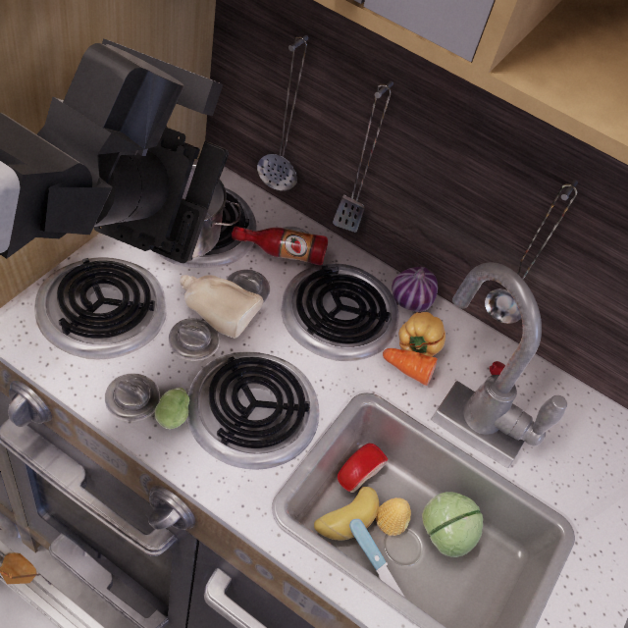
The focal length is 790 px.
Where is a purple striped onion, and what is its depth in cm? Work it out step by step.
Location: (423, 290)
Opposite edges: (391, 289), (437, 289)
Size in pixels = 437 - 391 = 46 px
True size: about 5.2 cm
Depth = focal length * true size / size in pixels = 790 * 5.2 / 46 = 89.3 cm
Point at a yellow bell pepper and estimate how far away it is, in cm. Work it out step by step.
Location: (432, 329)
Opposite edges: (399, 329), (444, 329)
Size in pixels = 444 - 399 = 45 px
True size: about 4.9 cm
Depth = focal length * true size / size in pixels = 790 * 4.9 / 45 = 86.0 cm
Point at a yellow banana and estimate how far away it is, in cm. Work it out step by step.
Location: (367, 508)
Opposite edges: (324, 536), (377, 498)
Size in pixels = sqrt((377 - 324)^2 + (536 - 498)^2) = 65 px
True size: about 6.9 cm
Depth = focal length * true size / size in pixels = 790 * 6.9 / 65 = 83.9 cm
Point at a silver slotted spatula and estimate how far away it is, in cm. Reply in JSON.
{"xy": [356, 203], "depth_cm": 91.5}
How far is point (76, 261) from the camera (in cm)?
89.0
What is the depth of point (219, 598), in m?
0.81
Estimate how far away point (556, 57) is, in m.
0.54
